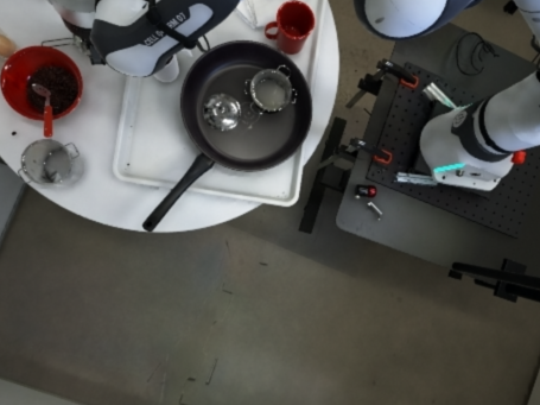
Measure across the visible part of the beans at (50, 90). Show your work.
Real size ≈ 11.2 cm
Edges: (36, 107), (68, 71)
Apparent size = √((68 − 36)² + (107 − 71)²) = 48 px
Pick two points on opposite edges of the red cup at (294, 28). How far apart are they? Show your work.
Real size ≈ 8.7 cm
Edges: (276, 14), (307, 37)
Apparent size = √((307 − 276)² + (37 − 14)²) = 39 px
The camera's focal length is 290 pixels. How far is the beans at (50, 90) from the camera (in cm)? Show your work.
Distance from the camera = focal length × real size / apparent size = 290 × 11.2 / 48 = 67.7 cm
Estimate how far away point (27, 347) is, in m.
1.336
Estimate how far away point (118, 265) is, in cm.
139.2
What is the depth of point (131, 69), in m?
0.436
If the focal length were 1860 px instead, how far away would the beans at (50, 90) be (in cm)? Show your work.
Distance from the camera = focal length × real size / apparent size = 1860 × 11.2 / 48 = 434.0 cm
